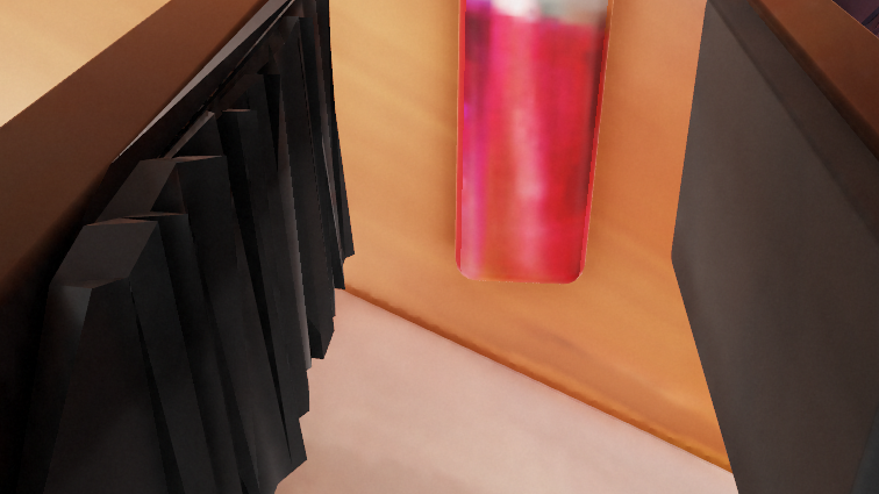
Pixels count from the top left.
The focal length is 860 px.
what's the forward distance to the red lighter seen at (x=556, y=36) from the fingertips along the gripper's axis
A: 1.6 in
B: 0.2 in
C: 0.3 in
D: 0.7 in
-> A
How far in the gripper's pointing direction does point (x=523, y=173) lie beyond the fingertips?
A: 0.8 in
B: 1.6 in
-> B
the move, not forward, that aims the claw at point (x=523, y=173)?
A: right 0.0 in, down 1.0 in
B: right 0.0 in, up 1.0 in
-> A
